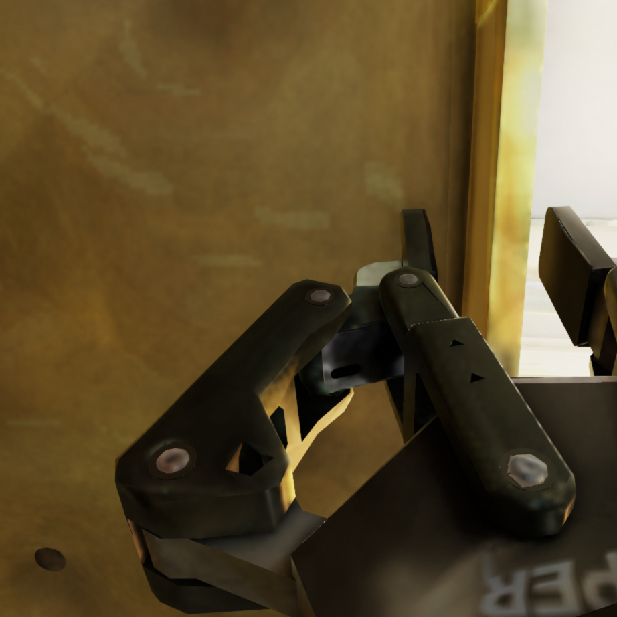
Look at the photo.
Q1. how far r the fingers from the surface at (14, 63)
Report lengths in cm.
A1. Around 16cm

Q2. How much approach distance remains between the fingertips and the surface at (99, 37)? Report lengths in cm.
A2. Around 5cm

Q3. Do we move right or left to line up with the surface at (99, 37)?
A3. Left

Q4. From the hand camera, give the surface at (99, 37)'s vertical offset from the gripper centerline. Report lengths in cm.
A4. Up by 5cm

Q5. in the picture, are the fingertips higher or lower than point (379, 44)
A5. Lower

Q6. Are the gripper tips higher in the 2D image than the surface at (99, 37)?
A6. No

